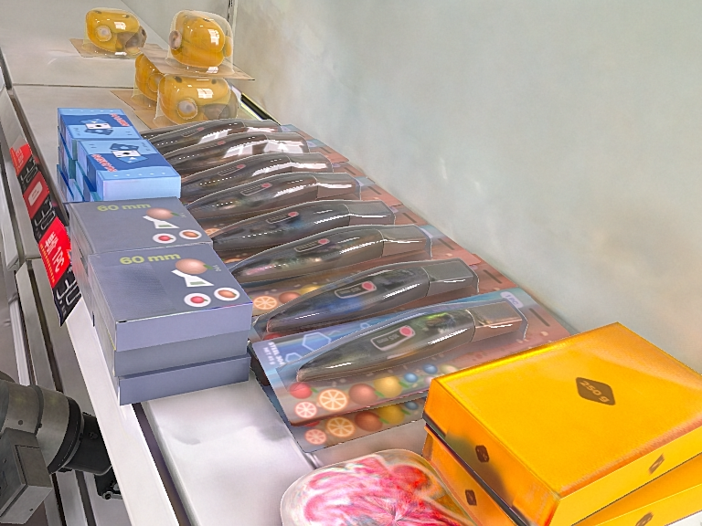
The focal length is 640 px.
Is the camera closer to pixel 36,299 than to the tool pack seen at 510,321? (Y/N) N
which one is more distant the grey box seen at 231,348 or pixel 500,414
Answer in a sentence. As for the grey box seen at 231,348 and pixel 500,414, the farther away is the grey box seen at 231,348.
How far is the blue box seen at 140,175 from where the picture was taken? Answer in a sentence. The blue box seen at 140,175 is at a depth of 48.8 cm.
